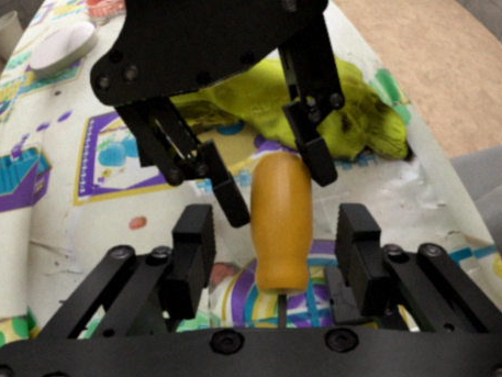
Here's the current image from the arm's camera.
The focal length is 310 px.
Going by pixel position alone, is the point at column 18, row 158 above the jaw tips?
yes
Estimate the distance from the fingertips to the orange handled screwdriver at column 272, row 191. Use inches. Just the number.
0.9
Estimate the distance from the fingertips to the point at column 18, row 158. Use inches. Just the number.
15.4
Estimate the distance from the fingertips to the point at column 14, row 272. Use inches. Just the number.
12.5
